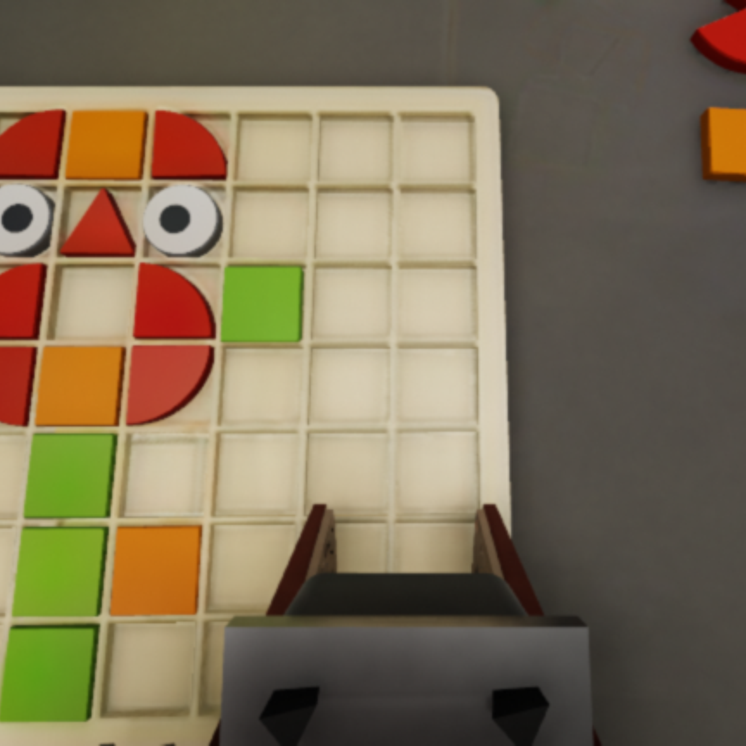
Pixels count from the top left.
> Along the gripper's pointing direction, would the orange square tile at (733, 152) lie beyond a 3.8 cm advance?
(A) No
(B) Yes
(B)
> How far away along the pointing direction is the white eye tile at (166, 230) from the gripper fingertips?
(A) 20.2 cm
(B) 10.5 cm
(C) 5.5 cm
(C)
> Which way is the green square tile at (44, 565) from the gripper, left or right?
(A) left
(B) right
(A)
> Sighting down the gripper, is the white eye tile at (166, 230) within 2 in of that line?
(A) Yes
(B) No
(B)
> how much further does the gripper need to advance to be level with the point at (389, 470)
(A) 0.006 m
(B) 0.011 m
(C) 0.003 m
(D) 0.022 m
(D)
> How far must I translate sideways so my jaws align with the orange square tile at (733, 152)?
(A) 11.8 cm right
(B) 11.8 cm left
(A)
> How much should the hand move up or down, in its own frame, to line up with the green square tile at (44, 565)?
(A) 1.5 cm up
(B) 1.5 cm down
(B)
